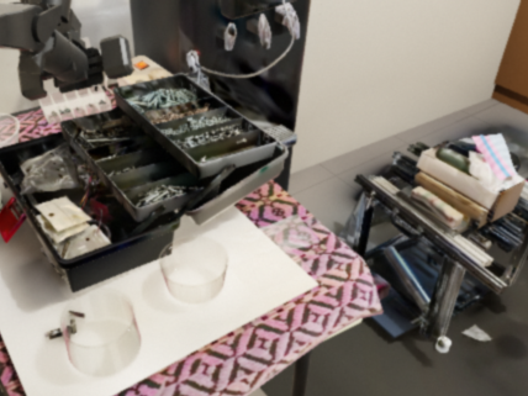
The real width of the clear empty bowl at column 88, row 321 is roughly 8.5 cm.
